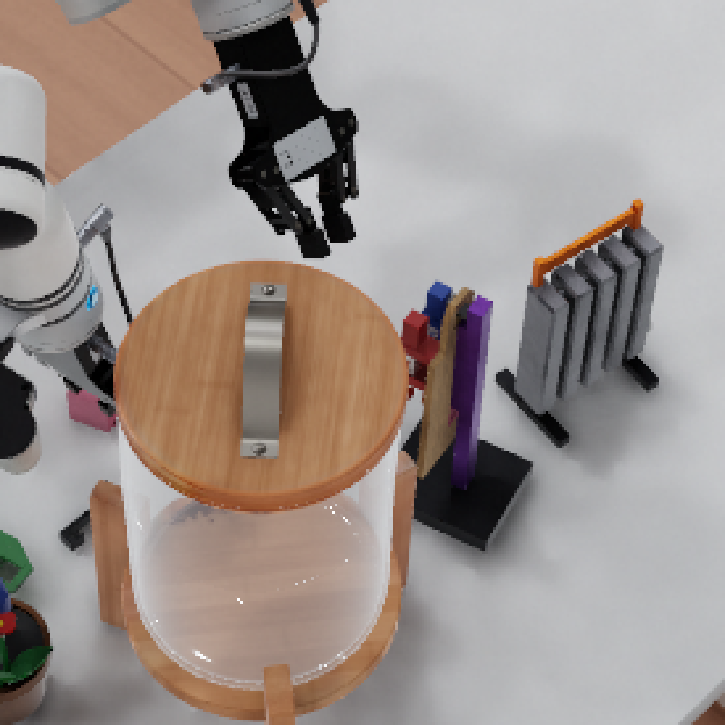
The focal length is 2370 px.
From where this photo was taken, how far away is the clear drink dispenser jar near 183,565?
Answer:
4.2 feet
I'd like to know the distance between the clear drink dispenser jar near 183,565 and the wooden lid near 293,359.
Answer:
0.4 feet
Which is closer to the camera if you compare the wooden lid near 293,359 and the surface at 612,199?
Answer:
The wooden lid near 293,359
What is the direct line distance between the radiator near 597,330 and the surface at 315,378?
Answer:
1.2 feet
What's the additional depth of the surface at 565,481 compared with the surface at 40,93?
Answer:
1.2 feet
